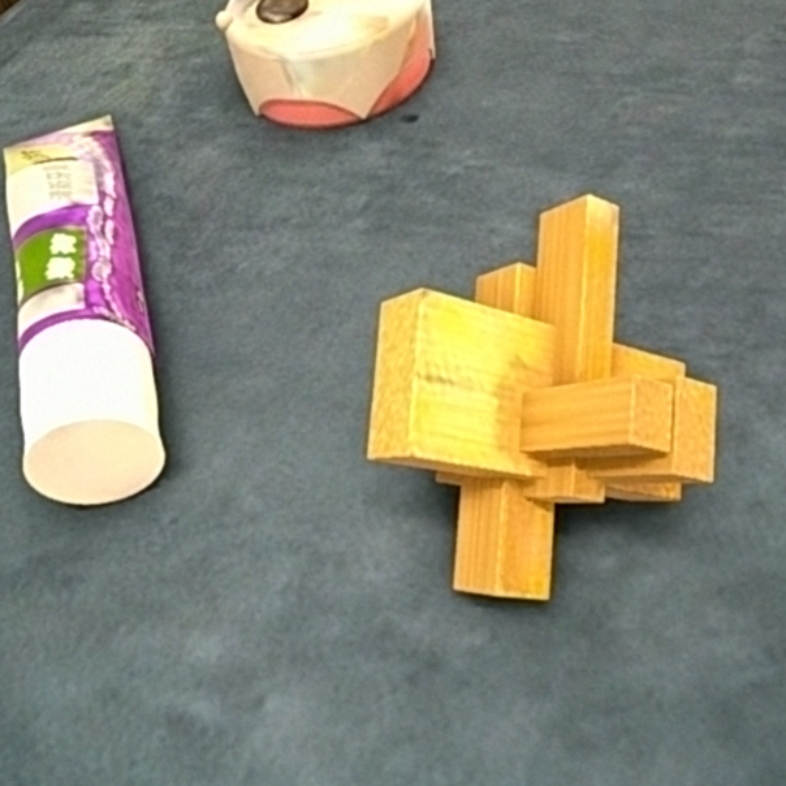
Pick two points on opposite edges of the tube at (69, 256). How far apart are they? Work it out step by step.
Physical size: about 3.4 cm
Opposite edges: (15, 266), (136, 246)
Size in the image = sqrt((136 - 15)^2 + (266 - 246)^2) = 123 px
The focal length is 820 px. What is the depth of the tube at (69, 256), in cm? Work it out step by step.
Depth = focal length * physical size / size in the image = 820 * 3.4 / 123 = 22.7 cm
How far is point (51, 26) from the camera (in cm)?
36.6
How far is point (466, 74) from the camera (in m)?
0.286
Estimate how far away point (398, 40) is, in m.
0.264
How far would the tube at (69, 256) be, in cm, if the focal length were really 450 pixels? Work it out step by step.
Depth = focal length * physical size / size in the image = 450 * 3.4 / 123 = 12.4 cm
